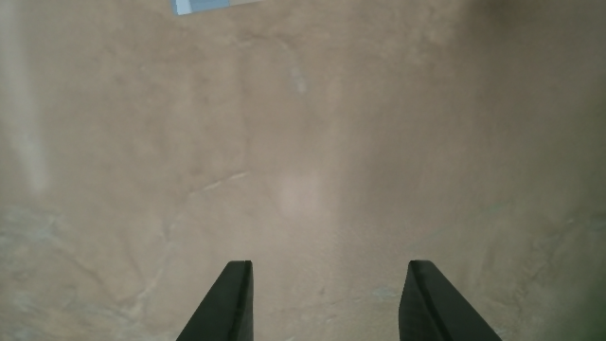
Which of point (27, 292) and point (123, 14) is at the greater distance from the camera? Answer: Point (27, 292) is farther.
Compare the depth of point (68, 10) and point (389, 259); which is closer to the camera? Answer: Point (68, 10) is closer to the camera.
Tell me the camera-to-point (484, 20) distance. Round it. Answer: 0.19 m, roughly.
